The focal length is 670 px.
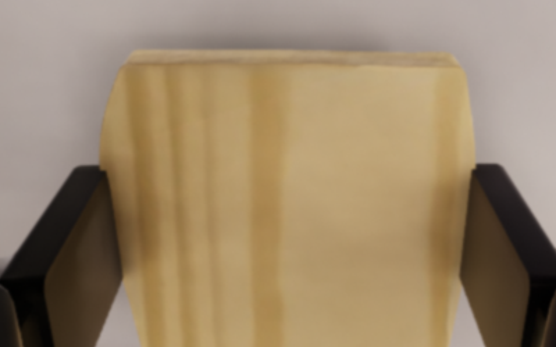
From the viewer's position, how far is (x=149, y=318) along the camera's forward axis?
0.129 meters

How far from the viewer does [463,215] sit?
0.386 feet

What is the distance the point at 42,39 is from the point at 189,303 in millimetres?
58

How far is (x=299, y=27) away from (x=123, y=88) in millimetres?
38

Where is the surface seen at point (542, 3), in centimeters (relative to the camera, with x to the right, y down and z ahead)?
(5.1, -3.2, 12.6)

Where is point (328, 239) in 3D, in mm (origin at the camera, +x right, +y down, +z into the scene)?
(9, 12, 121)

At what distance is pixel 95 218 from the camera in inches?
4.26

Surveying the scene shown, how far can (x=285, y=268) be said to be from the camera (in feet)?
0.405

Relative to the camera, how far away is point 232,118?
11.1cm

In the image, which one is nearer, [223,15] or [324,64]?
[324,64]

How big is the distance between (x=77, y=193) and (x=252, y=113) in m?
0.031

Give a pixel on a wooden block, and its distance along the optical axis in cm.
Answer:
[289, 168], 11.4 cm

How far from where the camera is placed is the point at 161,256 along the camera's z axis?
123mm

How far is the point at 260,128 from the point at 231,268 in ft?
0.093

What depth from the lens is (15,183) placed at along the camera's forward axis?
5.74 inches

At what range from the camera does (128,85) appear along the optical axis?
0.108 metres

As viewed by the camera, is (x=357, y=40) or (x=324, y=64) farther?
(x=357, y=40)

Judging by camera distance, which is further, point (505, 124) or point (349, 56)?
point (505, 124)
